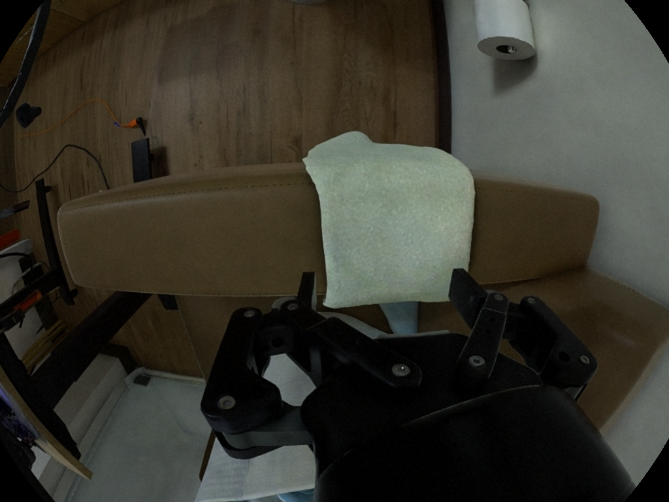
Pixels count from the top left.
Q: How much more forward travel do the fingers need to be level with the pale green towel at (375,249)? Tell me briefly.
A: Roughly 0.036 m ahead of the tips.
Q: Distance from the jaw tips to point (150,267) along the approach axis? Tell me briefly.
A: Point (150,267) is 0.034 m ahead.
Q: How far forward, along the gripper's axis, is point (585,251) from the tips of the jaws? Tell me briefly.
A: 0.060 m from the fingertips.
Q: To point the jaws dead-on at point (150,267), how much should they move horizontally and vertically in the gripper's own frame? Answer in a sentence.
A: The gripper should go 0.202 m to the left and 0.012 m down.
